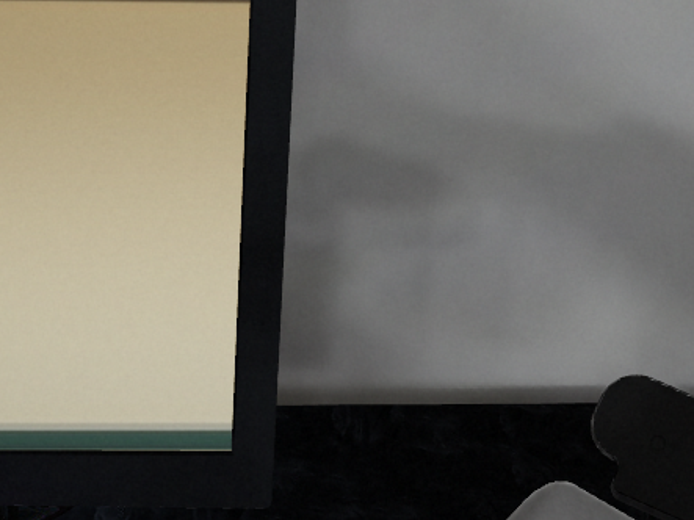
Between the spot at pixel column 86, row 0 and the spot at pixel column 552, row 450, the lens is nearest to the spot at pixel column 86, row 0.
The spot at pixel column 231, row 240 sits 1179 millimeters from the camera.
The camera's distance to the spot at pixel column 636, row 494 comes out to 1036 millimeters.
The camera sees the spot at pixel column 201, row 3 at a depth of 1110 millimeters.
